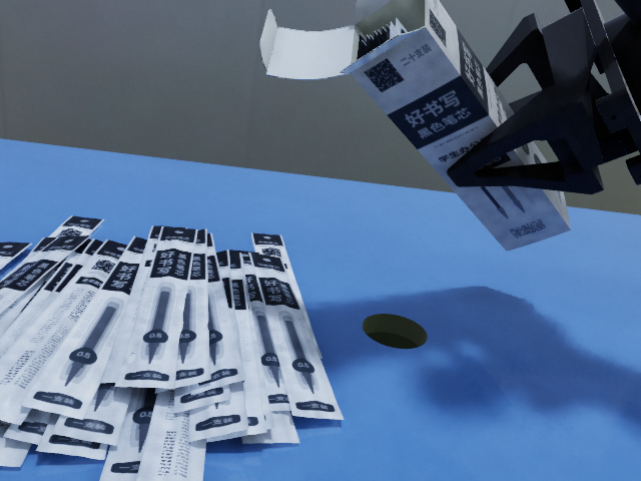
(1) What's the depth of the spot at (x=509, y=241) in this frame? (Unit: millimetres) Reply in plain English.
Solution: The camera is separated from the spot at (x=509, y=241) by 379 mm.
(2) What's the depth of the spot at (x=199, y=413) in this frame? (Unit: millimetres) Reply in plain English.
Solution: The camera is separated from the spot at (x=199, y=413) by 246 mm.
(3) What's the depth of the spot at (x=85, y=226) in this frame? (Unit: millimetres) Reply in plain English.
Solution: The camera is separated from the spot at (x=85, y=226) by 426 mm.
